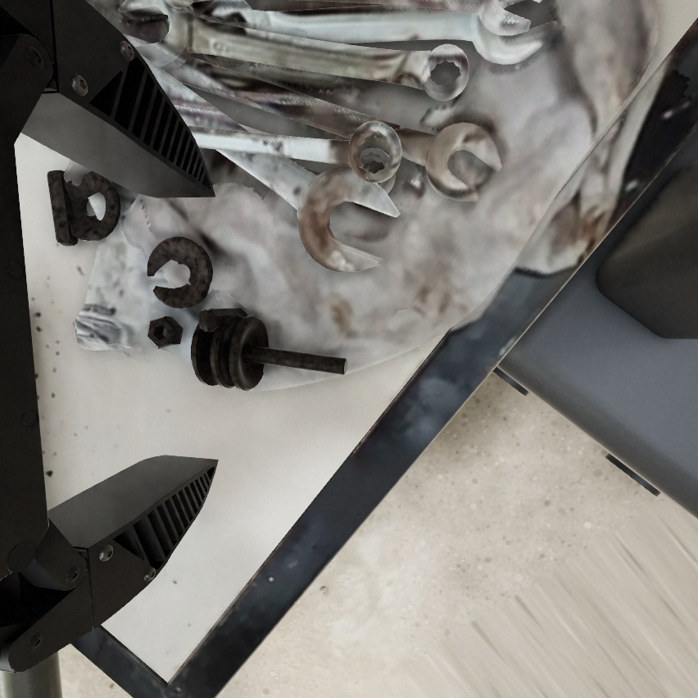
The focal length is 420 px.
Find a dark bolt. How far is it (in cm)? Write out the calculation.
Position in the image: (237, 343)
Edges: (191, 341), (347, 365)
Span in pixels = sqrt((347 - 191)^2 + (365 - 341)^2) = 158 px
Actual span: about 6.2 cm
Depth = focal length * actual span / span in pixels = 420 * 6.2 / 158 = 16.5 cm
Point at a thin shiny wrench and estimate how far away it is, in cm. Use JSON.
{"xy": [214, 140], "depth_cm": 17.0}
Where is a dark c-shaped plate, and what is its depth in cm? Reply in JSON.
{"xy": [189, 258], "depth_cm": 19.3}
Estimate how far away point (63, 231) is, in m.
0.197
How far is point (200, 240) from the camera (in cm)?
19.3
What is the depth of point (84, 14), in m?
0.092
